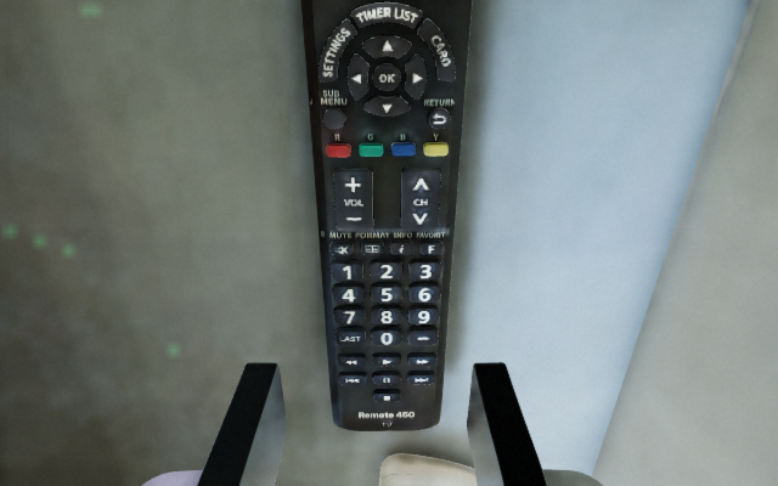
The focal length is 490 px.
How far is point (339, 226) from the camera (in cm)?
17.1
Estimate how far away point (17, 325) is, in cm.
22.2
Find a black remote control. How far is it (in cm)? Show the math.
Position in the image: (389, 186)
Endpoints: (317, 215), (455, 215)
Span in pixels = 455 − 317 = 138 px
Real span ≈ 4.9 cm
Distance = focal length × real span / span in pixels = 490 × 4.9 / 138 = 17.4 cm
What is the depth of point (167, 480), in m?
0.084
